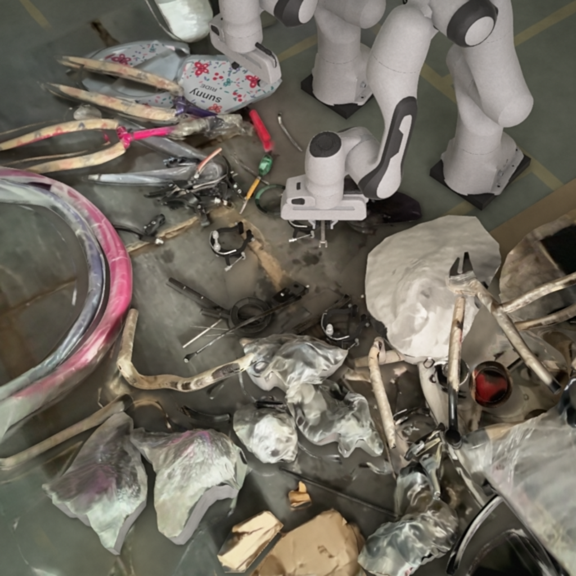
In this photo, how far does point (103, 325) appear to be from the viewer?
2292mm

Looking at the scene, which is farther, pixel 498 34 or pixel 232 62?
pixel 232 62

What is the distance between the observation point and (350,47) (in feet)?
8.307

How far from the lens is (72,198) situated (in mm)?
2497

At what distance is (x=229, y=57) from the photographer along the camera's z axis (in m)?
2.334

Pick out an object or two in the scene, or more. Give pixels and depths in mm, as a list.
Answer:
- bicycle wheel (473, 523): 2012 mm
- thin black rod (282, 468): 2131 mm

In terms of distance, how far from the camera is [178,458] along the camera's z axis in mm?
2036

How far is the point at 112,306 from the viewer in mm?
2315

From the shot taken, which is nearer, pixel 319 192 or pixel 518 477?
pixel 518 477

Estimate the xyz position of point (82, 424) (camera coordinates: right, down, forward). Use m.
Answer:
(-0.454, 0.302, 2.186)

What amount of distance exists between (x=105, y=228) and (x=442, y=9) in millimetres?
999

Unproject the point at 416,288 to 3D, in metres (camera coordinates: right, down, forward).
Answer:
(0.285, 0.001, 2.185)

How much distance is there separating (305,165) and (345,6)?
0.470 metres

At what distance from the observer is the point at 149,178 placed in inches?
100.37

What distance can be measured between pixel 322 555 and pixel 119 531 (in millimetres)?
417

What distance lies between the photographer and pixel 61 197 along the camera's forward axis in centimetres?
251.3

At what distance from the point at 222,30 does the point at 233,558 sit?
3.792 feet

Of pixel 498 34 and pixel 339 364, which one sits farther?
pixel 339 364
